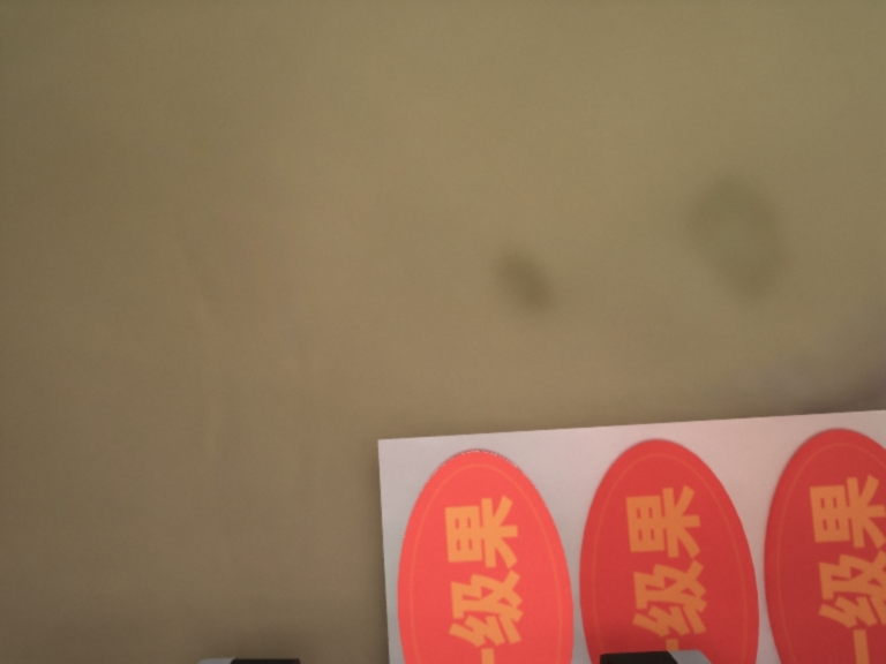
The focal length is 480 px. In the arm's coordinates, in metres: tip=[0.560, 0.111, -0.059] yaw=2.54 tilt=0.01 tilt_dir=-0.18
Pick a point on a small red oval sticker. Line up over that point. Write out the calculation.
Small red oval sticker: pixel (477, 590)
Spot straight below the gripper: (451, 638)
Gap right in the image ≈ 0.005 m
Gap up in the image ≈ 0.008 m
Image right, in the arm's axes = (cos(yaw), sin(yaw)) = (cos(2.54), sin(2.54)) = (-0.824, 0.566)
Image up, in the arm's axes = (-sin(yaw), cos(yaw)) = (-0.566, -0.824)
Move = gap right * image right + gap up * image up = 0.005 * (-0.824, 0.566) + 0.008 * (-0.566, -0.824) = (-0.009, -0.004) m
Goal = tip + move = (0.560, 0.111) + (-0.009, -0.004) = (0.551, 0.107) m
Distance to move = sqrt((-0.009)^2 + (-0.004)^2) = 0.010 m
Lined up already (within 0.02 m)? 0.010 < 0.02, so yes
